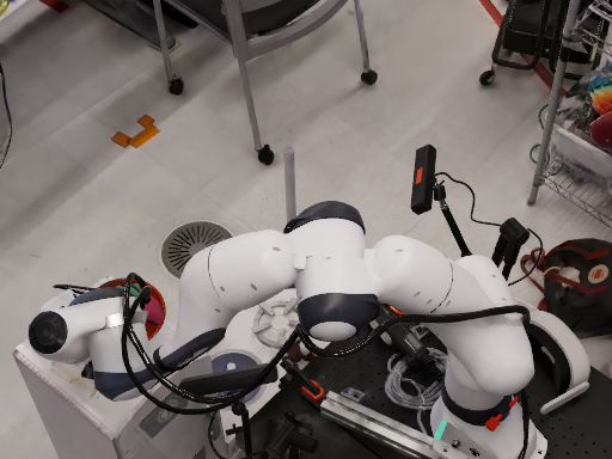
The z-distance from the camera to the point at (68, 344) is 1.79 metres.
From the viewpoint of this photo, the point at (91, 297) is 1.83 metres away.
Of the headset near (560, 349) and the point at (246, 85), the more remote from the camera is the point at (246, 85).
